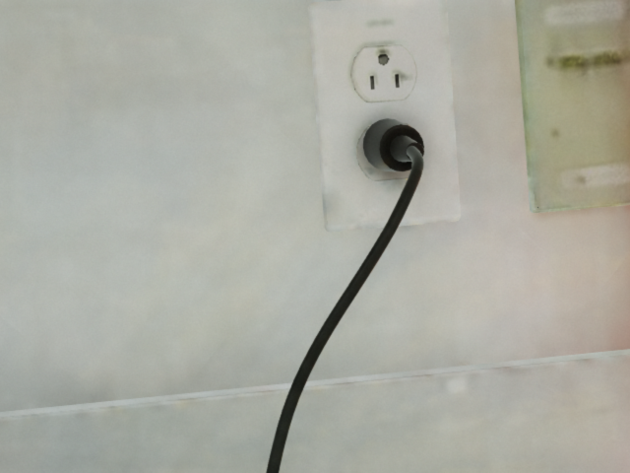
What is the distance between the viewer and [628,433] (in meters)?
0.93

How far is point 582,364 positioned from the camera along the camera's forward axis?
3.039 feet

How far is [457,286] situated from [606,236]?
0.269 feet

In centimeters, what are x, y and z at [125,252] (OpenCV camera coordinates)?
(-9.2, 0.8, 90.1)

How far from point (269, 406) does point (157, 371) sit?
0.191 ft

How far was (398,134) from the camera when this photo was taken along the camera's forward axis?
889 mm

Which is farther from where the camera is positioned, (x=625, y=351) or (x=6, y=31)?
(x=625, y=351)

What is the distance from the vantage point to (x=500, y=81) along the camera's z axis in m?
0.93

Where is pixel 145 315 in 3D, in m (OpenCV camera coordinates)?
(-0.083, 0.039, 0.905)

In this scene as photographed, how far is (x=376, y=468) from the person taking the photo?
0.91 metres

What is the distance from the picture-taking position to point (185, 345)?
2.982 ft

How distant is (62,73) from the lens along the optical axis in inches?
35.05

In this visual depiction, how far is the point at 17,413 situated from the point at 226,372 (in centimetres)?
10.4

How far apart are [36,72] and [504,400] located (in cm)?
28.1

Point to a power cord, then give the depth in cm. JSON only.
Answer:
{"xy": [377, 247], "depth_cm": 80.6}

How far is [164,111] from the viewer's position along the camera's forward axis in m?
0.90
